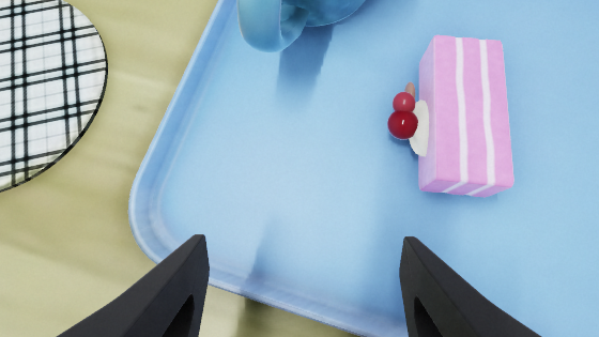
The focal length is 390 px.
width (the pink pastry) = 0.048m
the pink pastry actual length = 0.068m
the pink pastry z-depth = 0.160m
